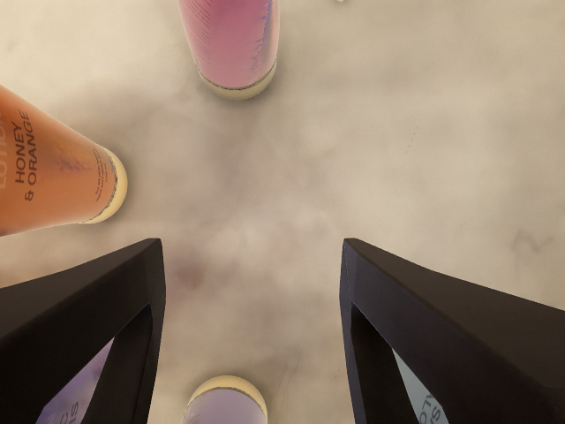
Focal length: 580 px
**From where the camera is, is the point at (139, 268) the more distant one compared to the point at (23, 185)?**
Nope

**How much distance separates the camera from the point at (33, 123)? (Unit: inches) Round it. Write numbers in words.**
Nine inches

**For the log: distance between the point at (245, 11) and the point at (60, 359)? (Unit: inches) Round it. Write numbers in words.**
Six inches

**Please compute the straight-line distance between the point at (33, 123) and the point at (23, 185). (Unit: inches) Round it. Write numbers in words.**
One inch

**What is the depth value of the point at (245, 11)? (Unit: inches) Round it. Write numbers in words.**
Eight inches

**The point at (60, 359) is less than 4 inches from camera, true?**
Yep

